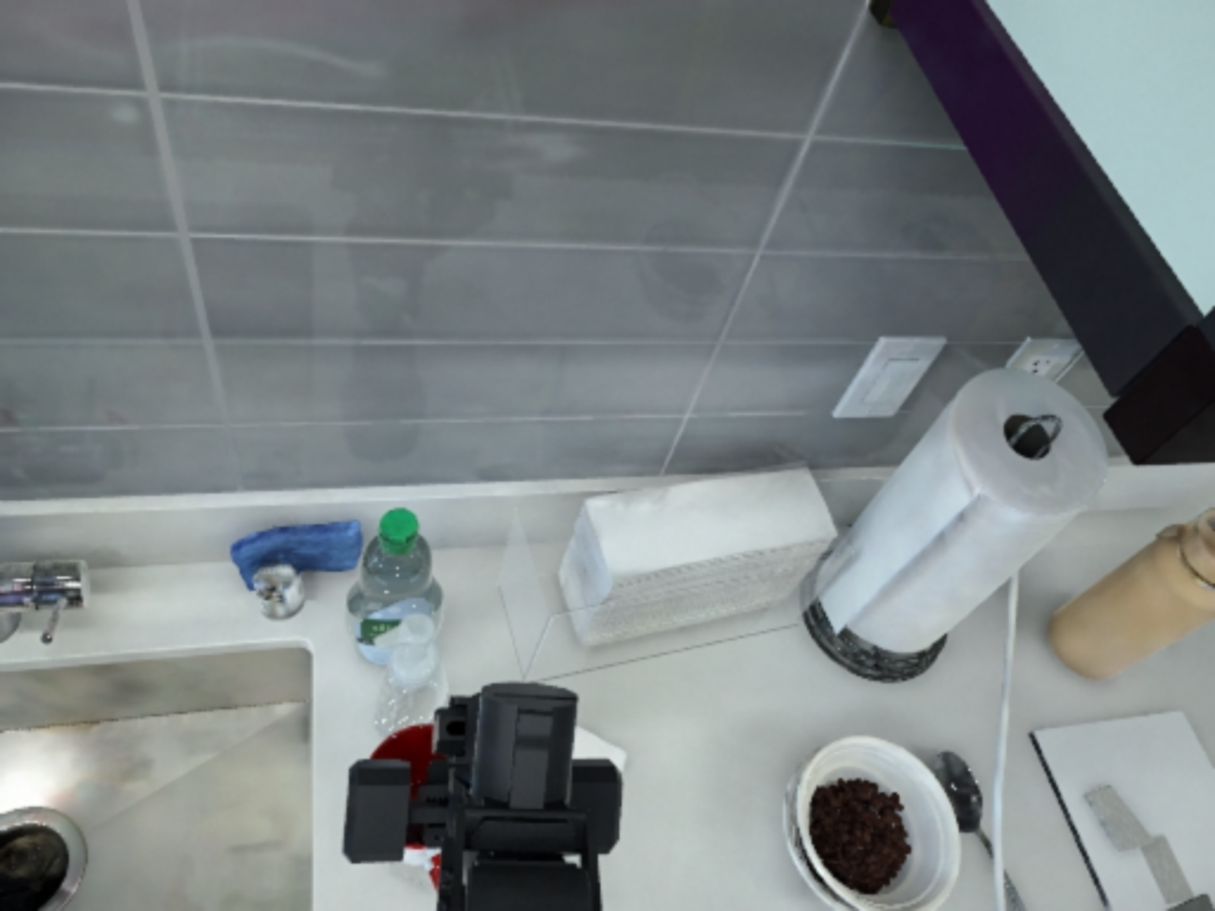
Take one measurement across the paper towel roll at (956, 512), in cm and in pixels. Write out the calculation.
True size ≈ 33.0 cm
Edges: (835, 634), (1073, 396)
Size in the image = √((1073 - 835)² + (634 - 396)²) = 337 px
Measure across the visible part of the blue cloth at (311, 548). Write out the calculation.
True size ≈ 11.5 cm
Edges: (237, 564), (362, 538)
Size in the image = √((362 - 237)² + (564 - 538)²) = 128 px
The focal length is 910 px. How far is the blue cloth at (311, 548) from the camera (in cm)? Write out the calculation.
Depth = focal length × true size / size in the image = 910 × 11.5 / 128 = 81.8 cm
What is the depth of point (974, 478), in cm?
72.6
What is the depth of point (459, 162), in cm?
58.0
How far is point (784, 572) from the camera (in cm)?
91.4
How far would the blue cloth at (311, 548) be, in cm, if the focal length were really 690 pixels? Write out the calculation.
Depth = focal length × true size / size in the image = 690 × 11.5 / 128 = 62.0 cm
